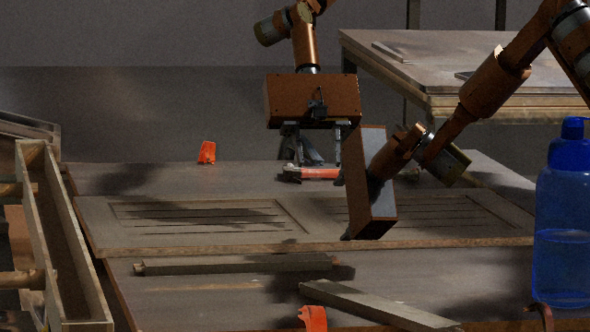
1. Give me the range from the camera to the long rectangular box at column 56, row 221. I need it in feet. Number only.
9.8
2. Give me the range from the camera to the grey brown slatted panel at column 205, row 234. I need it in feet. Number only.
9.0
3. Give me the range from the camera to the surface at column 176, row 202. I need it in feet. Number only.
9.8
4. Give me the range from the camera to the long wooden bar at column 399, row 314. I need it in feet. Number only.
7.5
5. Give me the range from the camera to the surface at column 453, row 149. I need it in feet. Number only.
7.9
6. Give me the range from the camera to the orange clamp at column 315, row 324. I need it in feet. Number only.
7.2
